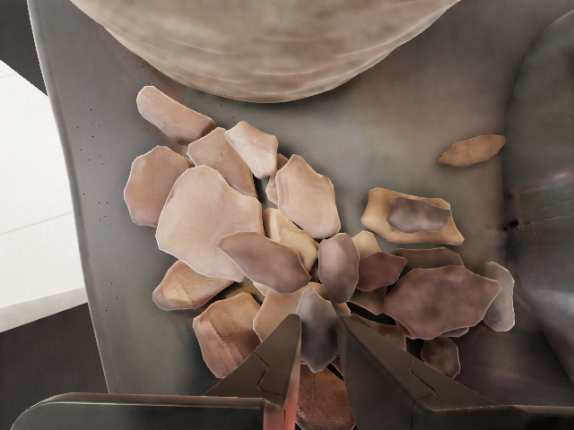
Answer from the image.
Now find how far the small stone located at <317, 332> is from the spot at pixel <225, 90>.
11.1 cm
The small stone located at <317, 332> — depth?
9.9 cm
Work out how far the heaped brown stone located at <317, 218> is from the spot at pixel <480, 339>.
12.2 cm
